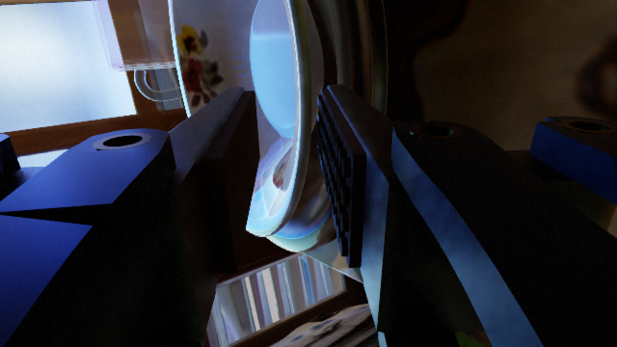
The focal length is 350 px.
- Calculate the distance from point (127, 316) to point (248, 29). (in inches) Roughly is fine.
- around 9 in
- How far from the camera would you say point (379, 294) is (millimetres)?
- around 45 mm
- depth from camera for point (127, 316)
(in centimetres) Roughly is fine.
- around 4 cm
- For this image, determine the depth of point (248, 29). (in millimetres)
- around 236 mm
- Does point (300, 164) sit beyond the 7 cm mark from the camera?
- yes
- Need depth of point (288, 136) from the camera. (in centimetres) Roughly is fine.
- around 22 cm
